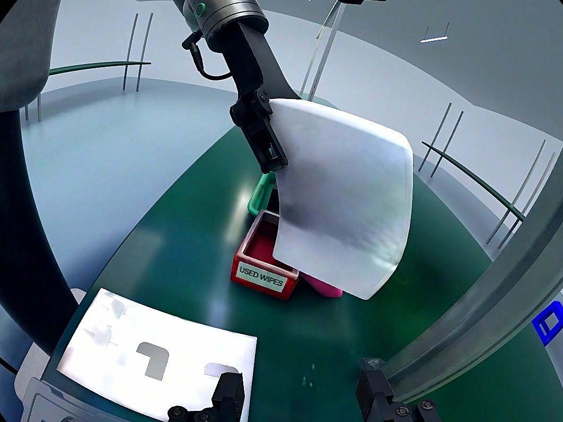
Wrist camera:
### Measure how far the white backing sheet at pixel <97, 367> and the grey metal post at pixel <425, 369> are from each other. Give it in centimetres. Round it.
roughly 29 cm

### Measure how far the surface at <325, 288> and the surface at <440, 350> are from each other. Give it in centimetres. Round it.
roughly 18 cm

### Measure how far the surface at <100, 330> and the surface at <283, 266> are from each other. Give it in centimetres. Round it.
roughly 25 cm

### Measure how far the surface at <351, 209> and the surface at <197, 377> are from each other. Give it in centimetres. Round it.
roughly 20 cm

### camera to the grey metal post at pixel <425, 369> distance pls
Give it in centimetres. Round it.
roughly 13 cm

